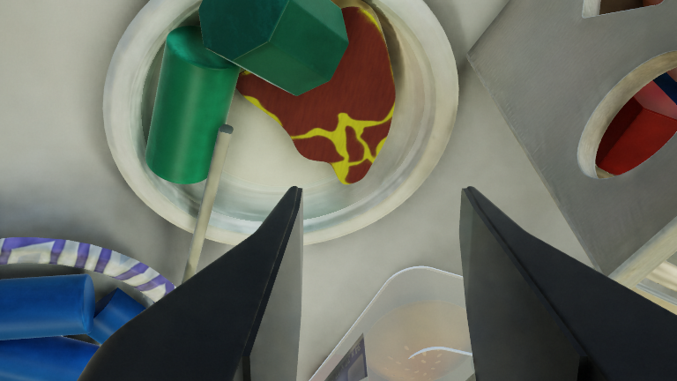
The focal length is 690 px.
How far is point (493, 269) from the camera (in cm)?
12.7
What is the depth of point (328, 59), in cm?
25.5
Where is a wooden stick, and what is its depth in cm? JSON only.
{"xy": [220, 146], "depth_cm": 28.4}
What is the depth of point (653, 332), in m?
0.093
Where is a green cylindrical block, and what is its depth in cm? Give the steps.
Pixel: (184, 90)
Endpoints: (155, 98), (229, 112)
Size in pixels = √((229 − 155)² + (112 − 98)²) = 75 px
Physical size ≈ 2.9 cm
Distance from the camera = focal length × physical size / size in pixels = 690 × 2.9 / 75 = 26.7 cm
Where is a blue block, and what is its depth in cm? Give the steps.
Pixel: (48, 305)
Endpoints: (44, 276), (48, 336)
Size in pixels = √((48 − 44)² + (336 − 276)²) = 60 px
Physical size ≈ 2.9 cm
Distance from the camera = focal length × physical size / size in pixels = 690 × 2.9 / 60 = 33.4 cm
